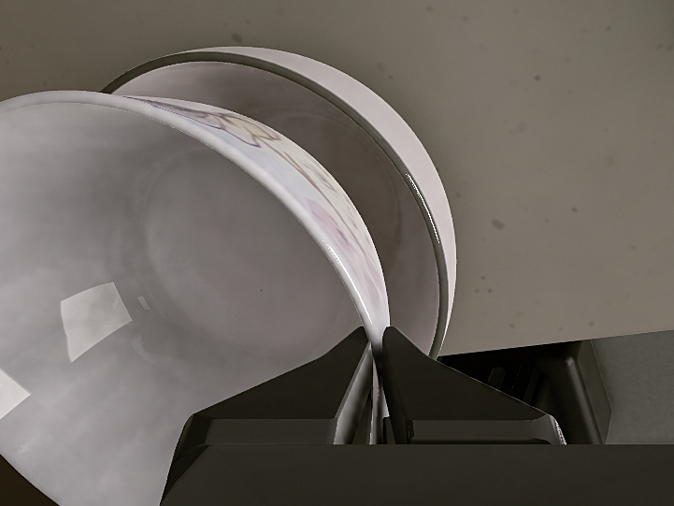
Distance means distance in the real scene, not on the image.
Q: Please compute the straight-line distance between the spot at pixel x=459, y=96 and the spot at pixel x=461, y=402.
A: 14.5 cm
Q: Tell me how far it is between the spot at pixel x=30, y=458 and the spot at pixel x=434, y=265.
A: 11.4 cm
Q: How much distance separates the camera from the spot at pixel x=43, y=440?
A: 22.9 cm
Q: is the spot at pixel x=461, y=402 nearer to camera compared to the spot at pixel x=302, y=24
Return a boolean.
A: true
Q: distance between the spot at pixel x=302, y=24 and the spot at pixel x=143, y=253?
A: 7.8 cm
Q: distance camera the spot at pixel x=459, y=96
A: 24.9 cm
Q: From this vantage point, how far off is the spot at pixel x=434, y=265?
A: 24.8 cm
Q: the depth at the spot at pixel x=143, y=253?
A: 24.4 cm
